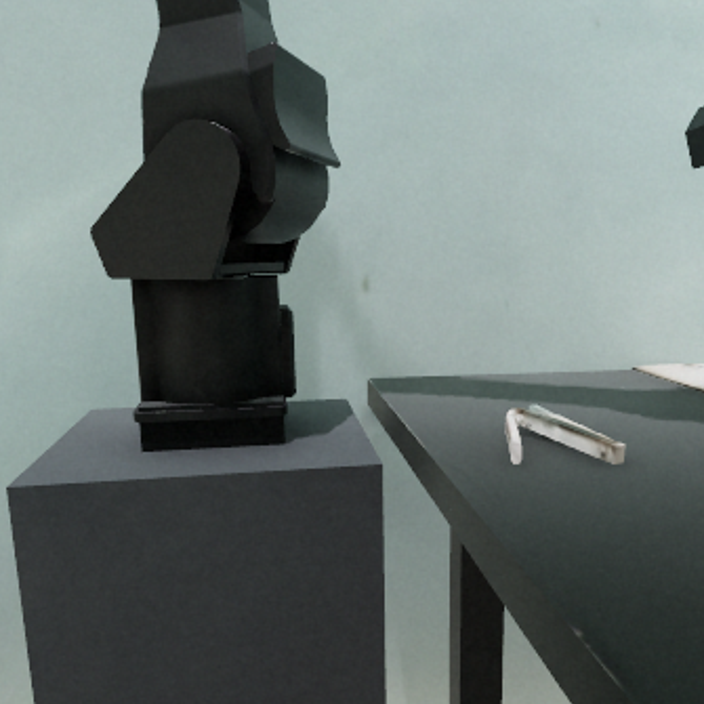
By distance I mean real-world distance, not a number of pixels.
Say how far the spot at pixel 190,364 is from the spot at pixel 364,549.
11.0 centimetres
Say how far the spot at pixel 270,318 is from the spot at pixel 91,604.
13.9 centimetres
Say how far the spot at pixel 171,345 is from the spot at pixel 236,412.
4.0 centimetres
Are the camera and the spot at pixel 270,318 less than 10 centimetres apart?
no
How far away does the spot at pixel 364,549 sit from the point where this was shot?
30.3 centimetres
Distance of the spot at pixel 171,345 from the lens?
33.0 centimetres
